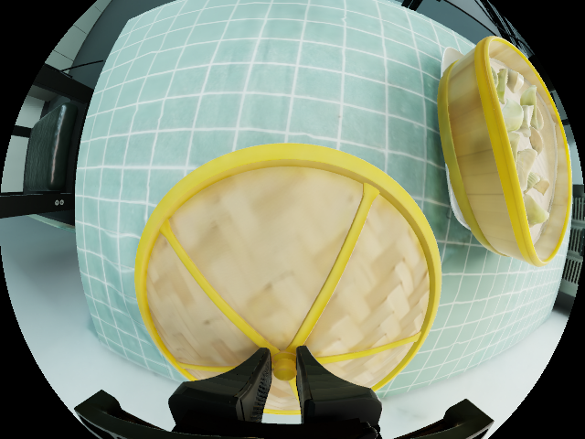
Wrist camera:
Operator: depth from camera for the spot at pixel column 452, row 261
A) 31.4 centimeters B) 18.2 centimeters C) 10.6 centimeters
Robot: B
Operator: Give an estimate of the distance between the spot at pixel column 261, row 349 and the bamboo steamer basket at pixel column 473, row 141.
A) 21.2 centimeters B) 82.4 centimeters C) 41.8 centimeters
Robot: A
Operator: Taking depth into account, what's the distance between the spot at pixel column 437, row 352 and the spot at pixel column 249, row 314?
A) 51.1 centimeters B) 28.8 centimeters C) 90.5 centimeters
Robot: B
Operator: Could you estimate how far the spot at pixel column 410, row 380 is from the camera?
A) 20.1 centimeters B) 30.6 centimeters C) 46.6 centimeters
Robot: A
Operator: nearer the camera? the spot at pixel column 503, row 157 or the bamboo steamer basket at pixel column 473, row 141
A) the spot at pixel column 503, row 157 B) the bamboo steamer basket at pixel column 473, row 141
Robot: A
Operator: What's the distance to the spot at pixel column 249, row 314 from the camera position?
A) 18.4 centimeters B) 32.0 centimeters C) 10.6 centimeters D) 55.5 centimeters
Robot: C
